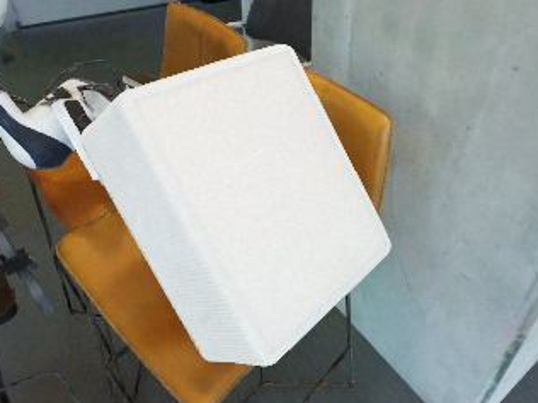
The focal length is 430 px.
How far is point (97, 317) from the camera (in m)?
1.47
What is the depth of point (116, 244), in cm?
82.3
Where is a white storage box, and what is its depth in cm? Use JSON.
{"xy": [246, 143], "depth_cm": 55.3}
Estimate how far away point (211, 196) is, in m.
0.51
